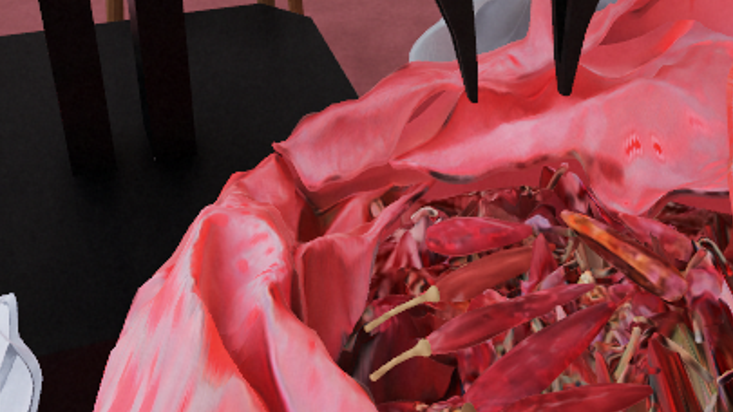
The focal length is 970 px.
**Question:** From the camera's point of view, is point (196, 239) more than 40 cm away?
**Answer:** Yes

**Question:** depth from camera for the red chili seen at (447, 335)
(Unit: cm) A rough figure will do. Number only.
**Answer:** 53

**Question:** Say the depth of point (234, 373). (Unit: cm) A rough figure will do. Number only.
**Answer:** 44

